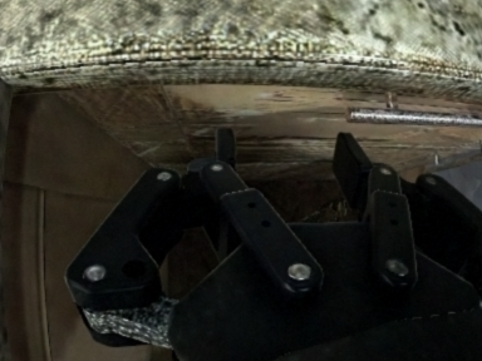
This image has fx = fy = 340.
The lateral move that lines the hand up with the surface at x=466, y=21 is 10.7 centimetres right.
Counting only the direction the gripper points, the surface at x=466, y=21 is ahead of the jaw tips by 1.3 centimetres.
The gripper's vertical error to the surface at x=466, y=21, expressed in its own frame, is 7.2 centimetres up.
